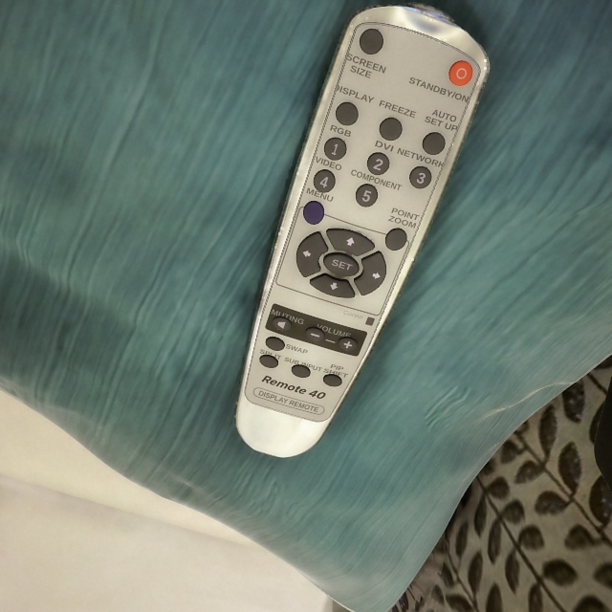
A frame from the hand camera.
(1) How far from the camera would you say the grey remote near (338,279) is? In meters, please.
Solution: 0.216 m
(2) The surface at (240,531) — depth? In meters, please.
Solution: 0.323 m
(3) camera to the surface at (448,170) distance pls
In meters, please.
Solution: 0.203 m
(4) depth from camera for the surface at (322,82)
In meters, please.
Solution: 0.209 m
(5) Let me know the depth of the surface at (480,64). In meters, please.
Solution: 0.192 m
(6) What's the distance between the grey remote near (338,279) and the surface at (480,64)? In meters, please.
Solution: 0.078 m
